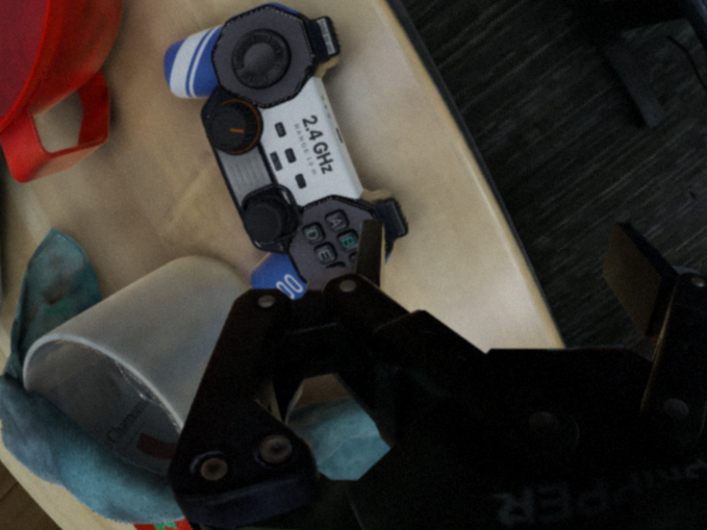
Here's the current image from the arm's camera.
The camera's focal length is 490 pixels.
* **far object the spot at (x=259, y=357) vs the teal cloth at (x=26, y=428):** the teal cloth at (x=26, y=428)
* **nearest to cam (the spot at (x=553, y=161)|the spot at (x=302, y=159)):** the spot at (x=302, y=159)
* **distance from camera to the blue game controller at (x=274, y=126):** 8 inches
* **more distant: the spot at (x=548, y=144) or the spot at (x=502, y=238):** the spot at (x=548, y=144)
